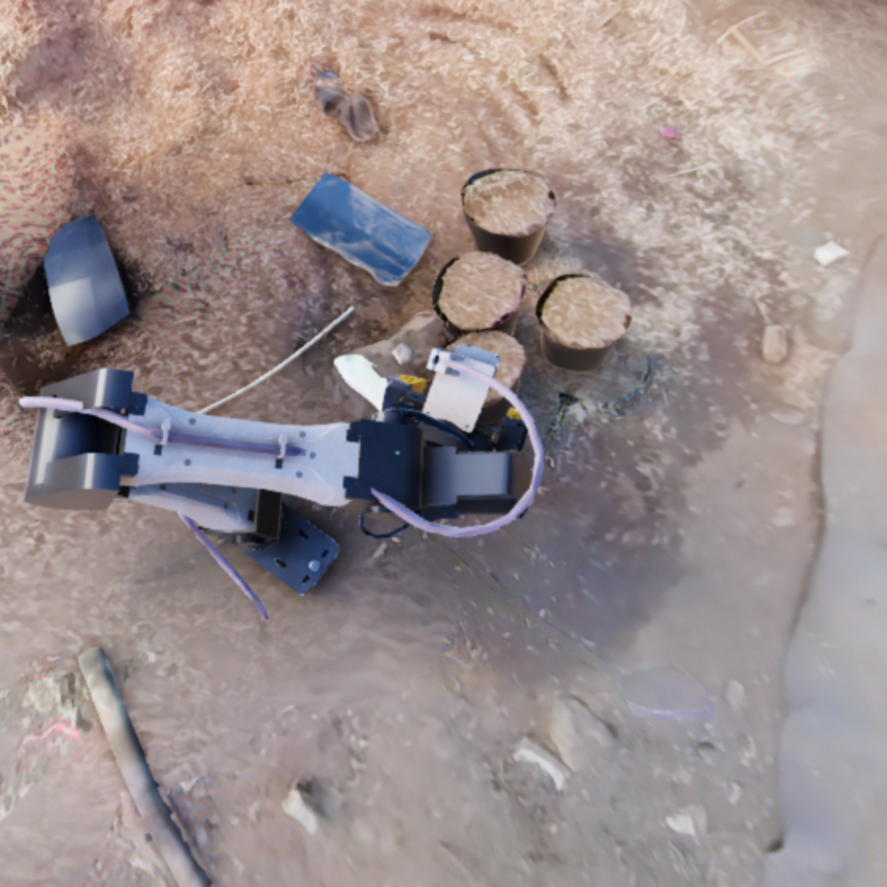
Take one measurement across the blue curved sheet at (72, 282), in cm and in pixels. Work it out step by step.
Real span ≈ 8.8 cm
Opposite edges: (48, 291), (117, 268)
Span in pixels = sqrt((117 - 48)^2 + (291 - 268)^2) = 73 px
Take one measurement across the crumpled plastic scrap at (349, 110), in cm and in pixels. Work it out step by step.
Real span ≈ 10.4 cm
Opposite edges: (313, 81), (376, 131)
Span in pixels = sqrt((376 - 313)^2 + (131 - 81)^2) = 80 px
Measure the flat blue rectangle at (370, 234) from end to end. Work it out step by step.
Real span ≈ 16.6 cm
Opposite edges: (308, 193), (415, 264)
Span in pixels = sqrt((415 - 308)^2 + (264 - 193)^2) = 128 px
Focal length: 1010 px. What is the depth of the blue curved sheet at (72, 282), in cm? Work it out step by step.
Depth = focal length * real span / span in pixels = 1010 * 8.8 / 73 = 121.8 cm
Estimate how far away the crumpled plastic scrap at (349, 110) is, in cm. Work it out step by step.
Depth = focal length * real span / span in pixels = 1010 * 10.4 / 80 = 131.3 cm
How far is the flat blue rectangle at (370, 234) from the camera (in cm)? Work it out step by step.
Depth = focal length * real span / span in pixels = 1010 * 16.6 / 128 = 131.0 cm
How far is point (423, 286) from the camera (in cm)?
126.6
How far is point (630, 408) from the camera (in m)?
1.222
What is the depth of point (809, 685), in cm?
110.4
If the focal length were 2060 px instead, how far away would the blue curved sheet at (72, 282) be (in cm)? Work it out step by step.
Depth = focal length * real span / span in pixels = 2060 * 8.8 / 73 = 248.3 cm
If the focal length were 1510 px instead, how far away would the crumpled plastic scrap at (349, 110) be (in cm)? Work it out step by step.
Depth = focal length * real span / span in pixels = 1510 * 10.4 / 80 = 196.3 cm
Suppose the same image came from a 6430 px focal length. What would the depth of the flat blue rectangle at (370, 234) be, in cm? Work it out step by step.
Depth = focal length * real span / span in pixels = 6430 * 16.6 / 128 = 833.9 cm
